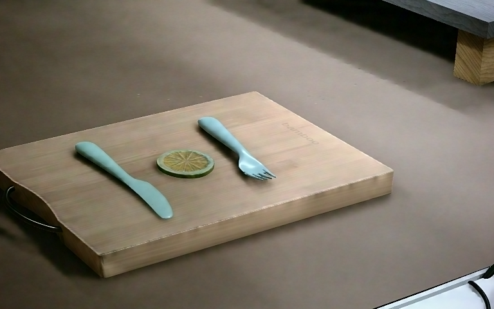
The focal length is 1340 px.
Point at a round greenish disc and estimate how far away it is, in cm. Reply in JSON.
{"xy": [198, 162], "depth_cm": 128.2}
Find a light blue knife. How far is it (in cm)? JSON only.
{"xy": [139, 185], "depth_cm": 123.3}
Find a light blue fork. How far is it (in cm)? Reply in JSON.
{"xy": [216, 126], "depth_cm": 134.8}
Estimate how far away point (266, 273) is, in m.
1.153
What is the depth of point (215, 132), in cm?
133.6
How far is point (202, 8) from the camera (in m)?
1.790
